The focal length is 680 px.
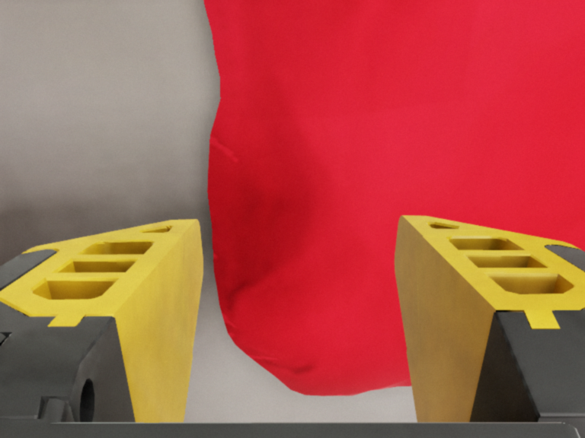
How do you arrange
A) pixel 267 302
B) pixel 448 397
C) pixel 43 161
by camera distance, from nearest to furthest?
pixel 448 397, pixel 43 161, pixel 267 302

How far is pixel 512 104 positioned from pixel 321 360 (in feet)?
0.32

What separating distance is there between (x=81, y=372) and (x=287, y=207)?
0.359ft

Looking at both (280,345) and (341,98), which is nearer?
(341,98)

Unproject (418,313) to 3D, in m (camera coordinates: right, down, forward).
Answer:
(0.024, 0.018, 0.130)

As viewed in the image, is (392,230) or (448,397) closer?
(448,397)

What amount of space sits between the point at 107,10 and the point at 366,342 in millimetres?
122

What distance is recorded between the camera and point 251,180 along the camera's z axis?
0.18m

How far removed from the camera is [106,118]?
17.0cm

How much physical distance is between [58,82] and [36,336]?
0.322ft

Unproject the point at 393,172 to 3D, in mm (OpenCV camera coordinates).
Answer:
(26, -12, 175)

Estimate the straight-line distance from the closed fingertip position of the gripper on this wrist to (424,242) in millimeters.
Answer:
34

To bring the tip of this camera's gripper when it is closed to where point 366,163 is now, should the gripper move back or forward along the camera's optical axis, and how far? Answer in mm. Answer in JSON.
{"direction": "forward", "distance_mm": 22}

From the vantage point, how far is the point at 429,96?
0.538 feet

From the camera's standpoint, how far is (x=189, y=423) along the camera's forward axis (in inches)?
2.62

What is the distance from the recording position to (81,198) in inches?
7.15

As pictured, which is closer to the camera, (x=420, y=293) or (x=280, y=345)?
(x=420, y=293)

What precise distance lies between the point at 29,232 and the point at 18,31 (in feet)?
0.18

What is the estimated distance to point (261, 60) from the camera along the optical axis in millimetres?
153

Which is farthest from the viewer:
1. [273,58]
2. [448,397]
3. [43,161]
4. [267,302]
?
[267,302]

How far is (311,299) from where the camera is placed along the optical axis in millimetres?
198

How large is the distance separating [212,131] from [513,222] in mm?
89

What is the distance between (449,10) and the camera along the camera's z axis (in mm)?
150

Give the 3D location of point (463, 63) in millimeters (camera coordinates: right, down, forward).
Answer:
(40, -37, 159)

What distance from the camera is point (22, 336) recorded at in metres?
0.08

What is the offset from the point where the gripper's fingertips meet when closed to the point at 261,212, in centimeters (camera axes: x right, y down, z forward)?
(-1.0, -0.8, 3.3)

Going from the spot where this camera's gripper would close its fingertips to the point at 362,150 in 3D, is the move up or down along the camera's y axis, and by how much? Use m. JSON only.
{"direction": "up", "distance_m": 0.023}
